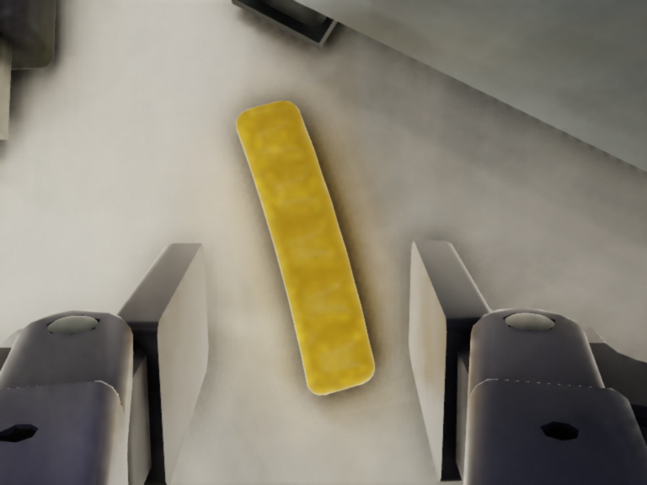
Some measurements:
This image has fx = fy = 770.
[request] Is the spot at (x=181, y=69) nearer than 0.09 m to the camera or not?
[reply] no
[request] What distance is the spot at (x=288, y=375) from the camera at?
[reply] approx. 0.139 m
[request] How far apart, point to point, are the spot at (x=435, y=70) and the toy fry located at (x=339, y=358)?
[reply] approx. 0.061 m
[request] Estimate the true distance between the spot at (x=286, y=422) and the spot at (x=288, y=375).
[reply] approx. 0.008 m
